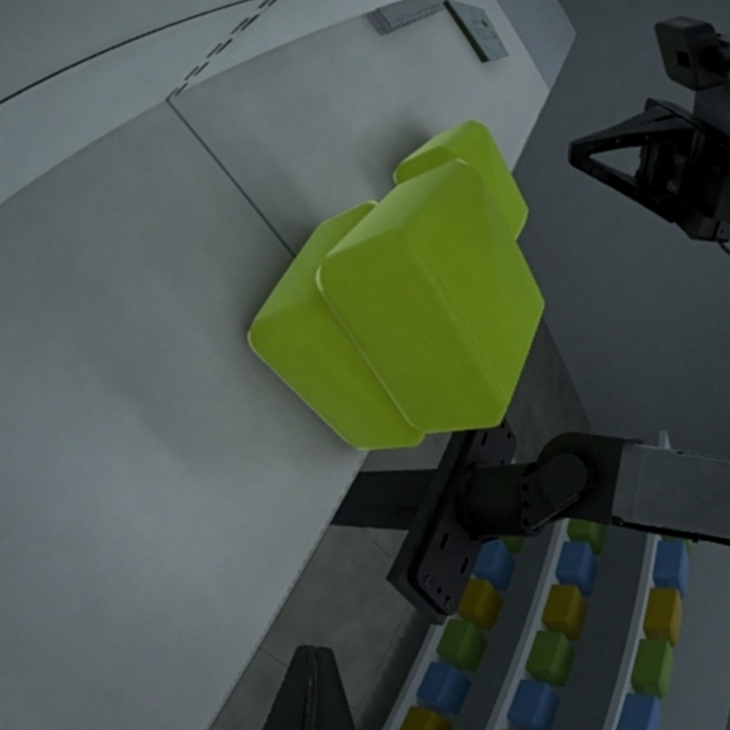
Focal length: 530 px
The thin rectangular slab at pixel 476,16 appears at a camera distance of 0.71m.
The z-distance from the camera to the grey rectangular block at pixel 419,3 is 0.57m.
Of point 291,715 and point 277,317, the one farther from the camera is point 277,317.
Relative to the camera, point 503,208 sits at a depth of 0.48m.
Depth comparison of point 624,510 and point 477,264: the farther is point 624,510.
Seen from the camera, point 702,539 lies at a depth of 0.31m.
The distance of the thin rectangular slab at pixel 476,16 from the grey rectangular block at pixel 419,3 is about 0.21m.
The distance from the camera to point 704,491 is 0.30m.
